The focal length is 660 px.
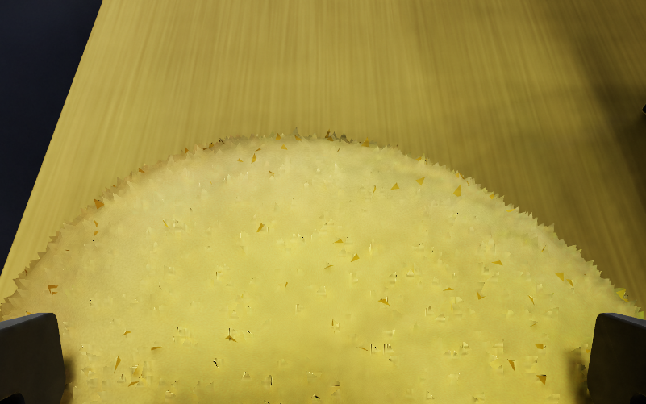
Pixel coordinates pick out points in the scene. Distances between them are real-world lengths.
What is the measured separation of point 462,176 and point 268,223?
7.0 cm

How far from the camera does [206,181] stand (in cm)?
15.6

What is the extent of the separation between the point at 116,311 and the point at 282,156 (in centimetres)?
5.8

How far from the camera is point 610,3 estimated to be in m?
0.39

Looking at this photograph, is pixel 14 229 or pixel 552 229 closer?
pixel 552 229

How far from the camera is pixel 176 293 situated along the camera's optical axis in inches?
4.84

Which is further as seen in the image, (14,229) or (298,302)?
(14,229)

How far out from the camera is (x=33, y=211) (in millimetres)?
292

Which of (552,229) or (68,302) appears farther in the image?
(552,229)

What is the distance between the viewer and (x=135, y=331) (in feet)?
0.40

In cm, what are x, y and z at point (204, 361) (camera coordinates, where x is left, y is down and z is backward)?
(2.0, 2.8, -11.4)

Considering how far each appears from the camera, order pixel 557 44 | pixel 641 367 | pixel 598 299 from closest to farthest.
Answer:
pixel 641 367
pixel 598 299
pixel 557 44

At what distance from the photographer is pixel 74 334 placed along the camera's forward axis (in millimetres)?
126

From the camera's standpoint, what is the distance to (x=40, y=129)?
506 millimetres

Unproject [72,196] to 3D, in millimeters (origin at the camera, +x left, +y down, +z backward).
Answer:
(114, -3, -298)

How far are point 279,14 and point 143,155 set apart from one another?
5.01 inches

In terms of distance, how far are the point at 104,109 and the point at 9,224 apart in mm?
341

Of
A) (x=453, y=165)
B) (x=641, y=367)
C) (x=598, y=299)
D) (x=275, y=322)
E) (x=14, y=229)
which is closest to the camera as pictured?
(x=641, y=367)

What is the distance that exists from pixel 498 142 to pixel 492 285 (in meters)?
0.20

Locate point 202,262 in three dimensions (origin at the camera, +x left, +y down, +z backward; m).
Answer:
(0.024, 0.012, -0.129)

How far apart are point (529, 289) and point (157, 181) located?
3.52 inches

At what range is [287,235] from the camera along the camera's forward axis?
0.13 metres

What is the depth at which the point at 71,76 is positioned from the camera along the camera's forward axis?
18.95 inches
